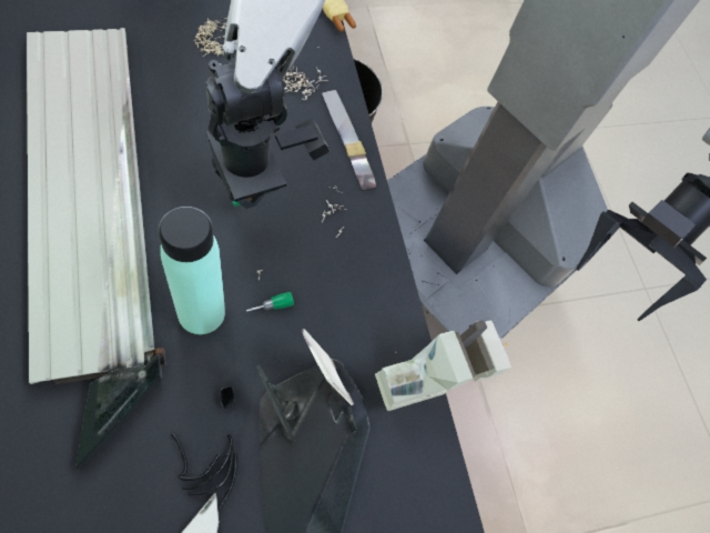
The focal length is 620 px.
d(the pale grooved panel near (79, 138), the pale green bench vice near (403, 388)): 56.7 cm.
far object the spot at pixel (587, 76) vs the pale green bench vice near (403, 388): The spot at pixel (587, 76).
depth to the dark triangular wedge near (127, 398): 73.0 cm.
